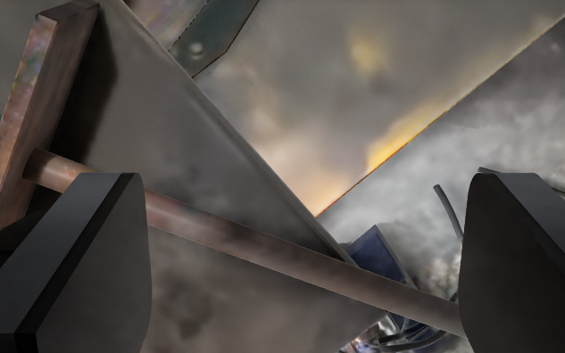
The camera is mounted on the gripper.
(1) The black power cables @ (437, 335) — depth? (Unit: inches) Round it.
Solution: About 32 inches.
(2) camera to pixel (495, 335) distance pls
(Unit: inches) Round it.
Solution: About 3 inches.
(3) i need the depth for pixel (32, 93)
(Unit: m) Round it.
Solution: About 0.17 metres.
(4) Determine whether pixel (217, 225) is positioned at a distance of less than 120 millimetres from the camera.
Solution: No.
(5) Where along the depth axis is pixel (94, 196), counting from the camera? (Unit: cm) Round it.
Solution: About 7 centimetres.
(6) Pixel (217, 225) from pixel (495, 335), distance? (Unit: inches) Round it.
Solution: About 6 inches.
